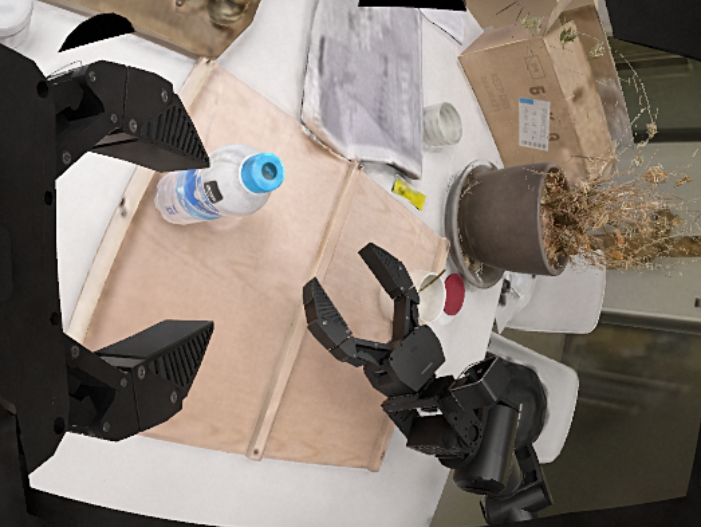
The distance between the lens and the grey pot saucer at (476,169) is 85.7 centimeters.
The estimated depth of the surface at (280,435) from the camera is 56.8 centimeters.
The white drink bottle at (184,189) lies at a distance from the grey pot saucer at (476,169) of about 66.5 centimeters.
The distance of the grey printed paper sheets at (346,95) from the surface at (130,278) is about 41.9 centimeters.
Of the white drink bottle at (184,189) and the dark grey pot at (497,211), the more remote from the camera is the dark grey pot.
